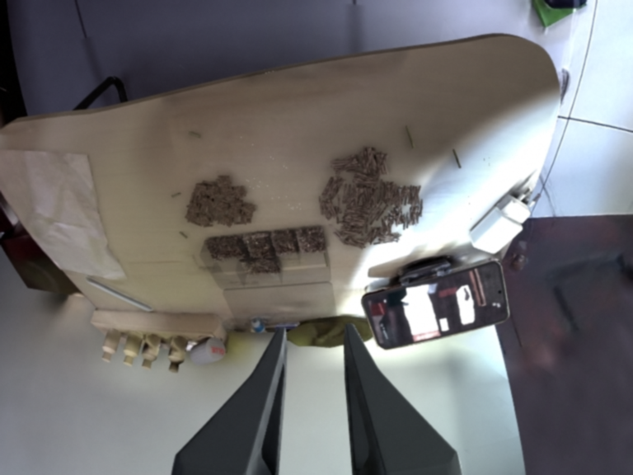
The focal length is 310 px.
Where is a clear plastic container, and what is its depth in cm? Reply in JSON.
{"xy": [283, 298], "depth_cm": 33.3}
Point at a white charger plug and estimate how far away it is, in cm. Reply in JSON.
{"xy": [500, 218], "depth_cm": 25.4}
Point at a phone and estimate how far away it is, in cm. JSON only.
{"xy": [461, 308], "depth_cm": 30.5}
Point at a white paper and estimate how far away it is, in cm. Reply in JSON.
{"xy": [44, 177], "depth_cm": 23.2}
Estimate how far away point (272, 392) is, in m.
0.09
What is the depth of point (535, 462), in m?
0.26
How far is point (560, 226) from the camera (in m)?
0.58
